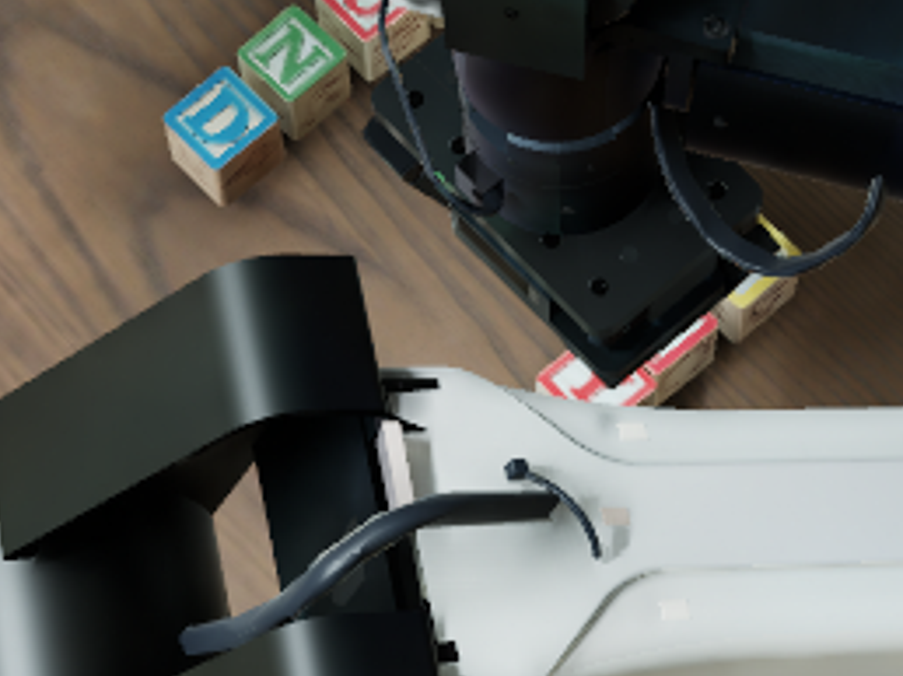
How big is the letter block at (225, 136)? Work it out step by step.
Physical span ≈ 4.0 cm
Opposite edges: (185, 96), (263, 174)
Apparent span = √((263 - 185)² + (174 - 96)²) = 110 px
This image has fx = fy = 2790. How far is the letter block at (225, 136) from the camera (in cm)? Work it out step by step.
Depth = focal length · physical span / apparent span = 2790 · 4.0 / 110 = 101.5 cm
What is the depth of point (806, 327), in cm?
97.2
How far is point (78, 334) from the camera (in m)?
1.002
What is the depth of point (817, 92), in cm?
68.3
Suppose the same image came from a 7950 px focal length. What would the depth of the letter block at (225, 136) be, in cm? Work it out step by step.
Depth = focal length · physical span / apparent span = 7950 · 4.0 / 110 = 289.1 cm
